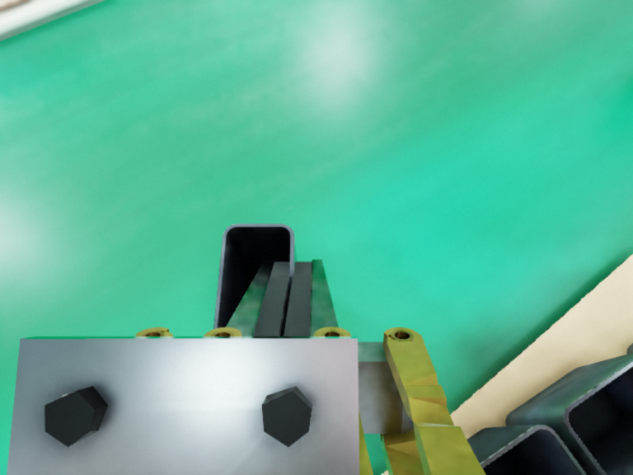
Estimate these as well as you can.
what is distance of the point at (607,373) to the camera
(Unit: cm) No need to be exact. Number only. 16
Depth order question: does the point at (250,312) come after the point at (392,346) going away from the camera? Yes.
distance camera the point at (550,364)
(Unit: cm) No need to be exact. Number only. 21
